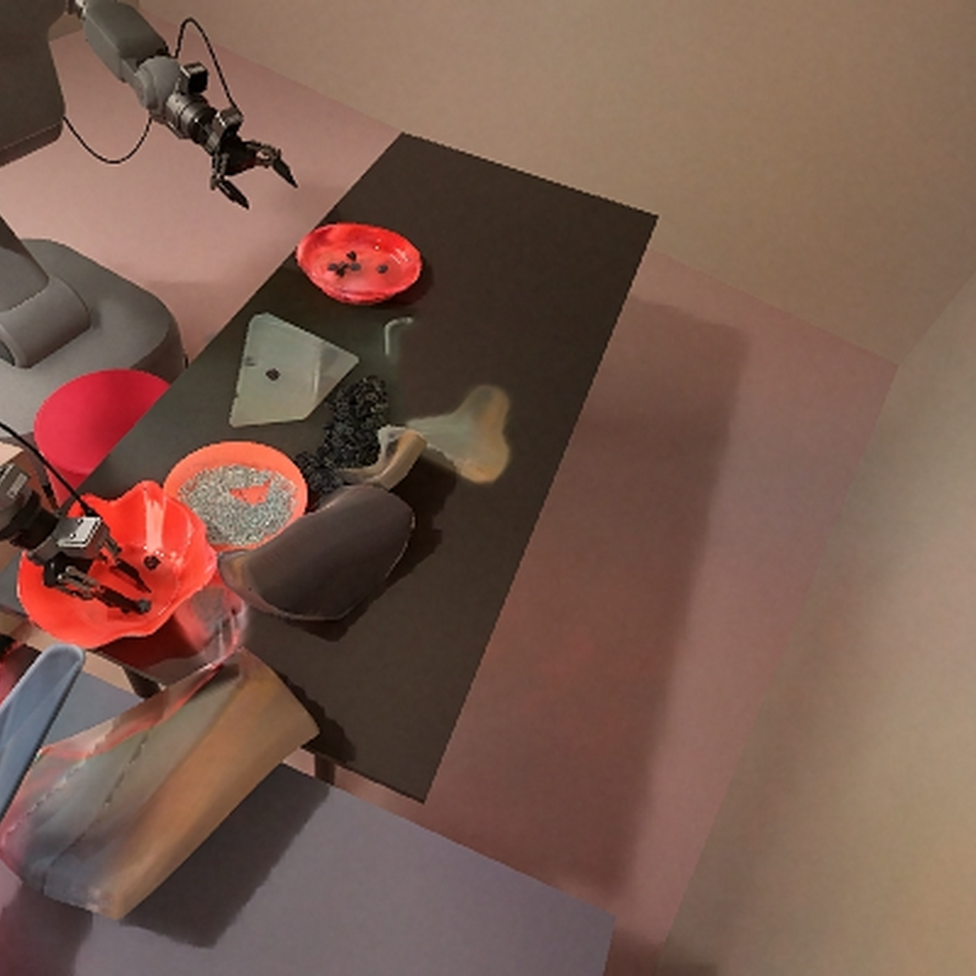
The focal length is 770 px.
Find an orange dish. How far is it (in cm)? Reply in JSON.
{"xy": [274, 462], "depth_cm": 114.2}
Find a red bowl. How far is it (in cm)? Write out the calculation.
Pixel: (330, 242)
Endpoints: (300, 264), (419, 264)
Apparent span = 419 - 300 = 119 px
True span: about 22.1 cm
Depth = focal length * true span / apparent span = 770 * 22.1 / 119 = 143.0 cm
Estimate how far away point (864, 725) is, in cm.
110.3
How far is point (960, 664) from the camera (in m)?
0.94
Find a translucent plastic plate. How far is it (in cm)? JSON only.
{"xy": [281, 347], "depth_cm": 130.6}
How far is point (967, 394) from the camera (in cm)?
156.8
